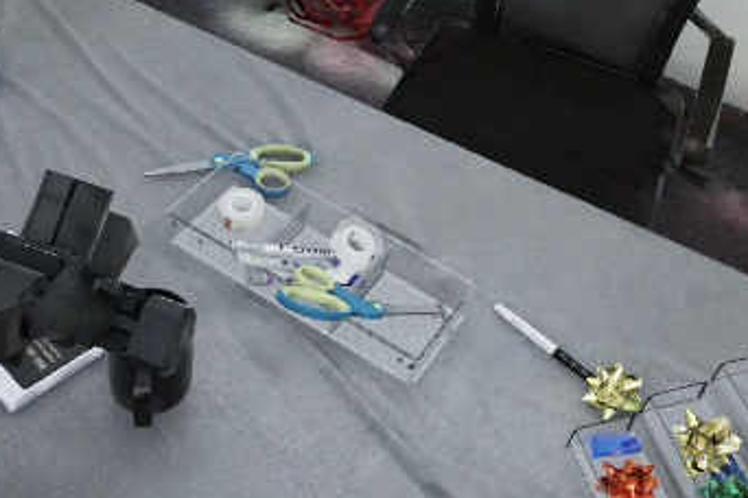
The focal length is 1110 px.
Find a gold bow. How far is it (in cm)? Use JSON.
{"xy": [624, 387], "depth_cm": 119.3}
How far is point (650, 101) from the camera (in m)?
2.041
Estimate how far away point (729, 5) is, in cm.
253.0
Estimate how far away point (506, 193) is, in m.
1.421
